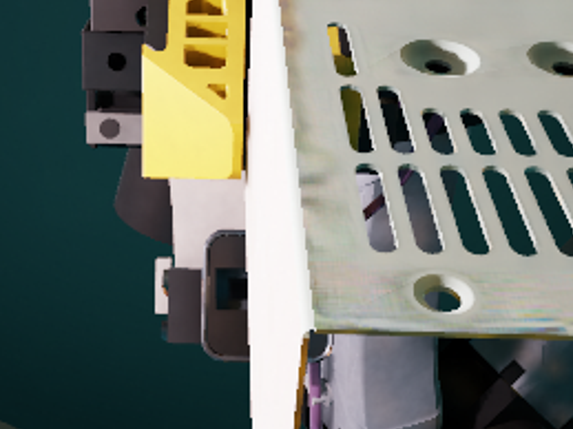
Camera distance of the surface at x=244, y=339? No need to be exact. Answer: 0.31 m
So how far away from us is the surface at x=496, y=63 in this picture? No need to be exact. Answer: 0.14 m
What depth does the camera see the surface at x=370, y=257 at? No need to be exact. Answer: 0.10 m
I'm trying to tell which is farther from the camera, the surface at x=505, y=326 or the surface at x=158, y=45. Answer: The surface at x=158, y=45
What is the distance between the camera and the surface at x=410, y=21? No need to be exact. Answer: 0.15 m
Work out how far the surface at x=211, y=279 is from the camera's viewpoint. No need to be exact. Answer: 0.31 m
